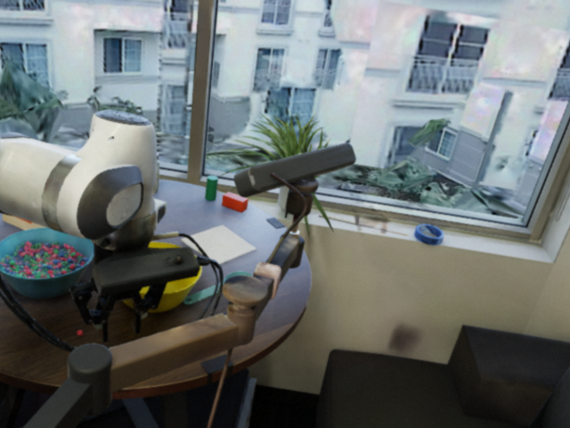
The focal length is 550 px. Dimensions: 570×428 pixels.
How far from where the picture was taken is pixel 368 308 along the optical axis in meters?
1.969

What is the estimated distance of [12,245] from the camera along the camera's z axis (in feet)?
3.406

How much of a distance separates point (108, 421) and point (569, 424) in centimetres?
126.3

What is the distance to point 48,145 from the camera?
2.104 ft

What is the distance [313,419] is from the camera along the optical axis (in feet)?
7.076

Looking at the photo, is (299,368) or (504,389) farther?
(299,368)

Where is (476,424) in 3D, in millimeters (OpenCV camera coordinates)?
(616, 676, 1746)

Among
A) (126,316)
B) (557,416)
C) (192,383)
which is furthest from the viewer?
(557,416)

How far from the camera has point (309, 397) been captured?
86.05 inches

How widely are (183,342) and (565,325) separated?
1.840 m

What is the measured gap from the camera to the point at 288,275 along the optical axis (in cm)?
117.9

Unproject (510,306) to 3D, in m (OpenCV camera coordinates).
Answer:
(0.796, 0.325, 1.918)

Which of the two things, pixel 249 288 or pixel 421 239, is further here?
pixel 421 239

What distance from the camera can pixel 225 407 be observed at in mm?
1370

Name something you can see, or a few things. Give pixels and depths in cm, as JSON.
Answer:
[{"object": "red block", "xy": [242, 202], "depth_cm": 138.5}, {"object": "blue tape roll", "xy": [440, 236], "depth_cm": 182.0}, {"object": "potted plant", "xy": [291, 147], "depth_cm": 171.7}, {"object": "blue bowl", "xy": [85, 245], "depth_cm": 106.8}]

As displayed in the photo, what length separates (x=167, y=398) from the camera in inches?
42.84

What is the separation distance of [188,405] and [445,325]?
3.392 feet

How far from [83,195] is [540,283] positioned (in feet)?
5.575
